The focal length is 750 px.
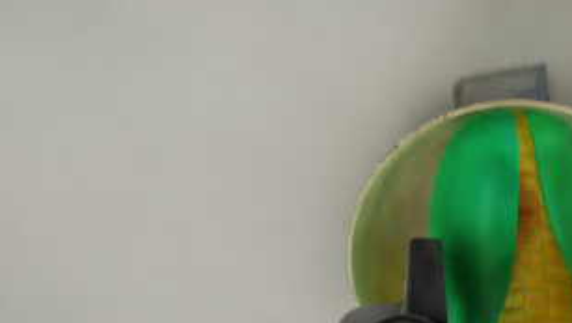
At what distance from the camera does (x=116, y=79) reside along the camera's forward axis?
222 mm

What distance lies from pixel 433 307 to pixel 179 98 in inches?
4.48

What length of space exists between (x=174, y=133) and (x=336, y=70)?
0.051m

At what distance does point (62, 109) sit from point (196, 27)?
0.047 meters

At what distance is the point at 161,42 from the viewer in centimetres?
21.6

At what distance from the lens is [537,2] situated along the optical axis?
19.6 cm

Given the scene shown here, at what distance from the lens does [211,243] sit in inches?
9.21

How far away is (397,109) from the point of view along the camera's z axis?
0.211 m

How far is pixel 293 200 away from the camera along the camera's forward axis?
0.225 metres

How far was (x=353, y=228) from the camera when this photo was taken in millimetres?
184

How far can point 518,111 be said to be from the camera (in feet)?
0.588

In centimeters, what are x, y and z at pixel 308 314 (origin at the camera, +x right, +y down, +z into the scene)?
(0.7, 4.7, 23.7)

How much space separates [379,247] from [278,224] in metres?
0.038

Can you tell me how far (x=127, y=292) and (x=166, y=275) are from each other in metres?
0.014

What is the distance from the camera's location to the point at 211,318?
242mm

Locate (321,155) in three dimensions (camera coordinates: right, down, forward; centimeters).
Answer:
(1.1, -0.2, 21.9)

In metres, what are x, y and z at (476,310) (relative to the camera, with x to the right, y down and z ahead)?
(0.043, 0.034, 0.168)

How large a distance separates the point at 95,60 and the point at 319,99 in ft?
0.212
